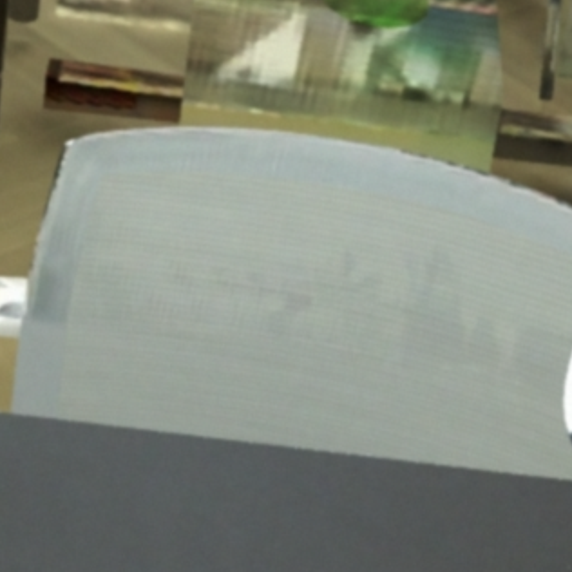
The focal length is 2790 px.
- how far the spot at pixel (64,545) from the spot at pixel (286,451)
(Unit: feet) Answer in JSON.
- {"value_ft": 0.6}
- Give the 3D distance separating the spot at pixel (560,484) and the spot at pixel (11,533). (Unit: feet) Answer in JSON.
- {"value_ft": 1.3}
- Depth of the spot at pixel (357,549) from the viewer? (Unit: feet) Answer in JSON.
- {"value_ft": 6.1}
